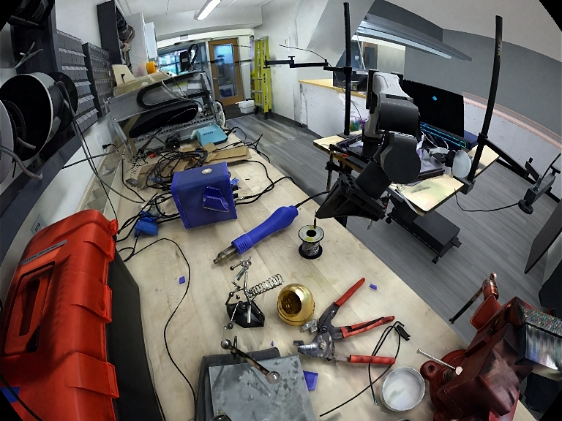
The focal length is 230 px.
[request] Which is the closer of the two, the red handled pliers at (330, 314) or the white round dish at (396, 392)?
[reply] The white round dish.
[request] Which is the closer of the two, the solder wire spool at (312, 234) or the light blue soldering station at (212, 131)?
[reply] The solder wire spool.
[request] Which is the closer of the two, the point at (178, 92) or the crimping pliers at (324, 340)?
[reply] The crimping pliers at (324, 340).
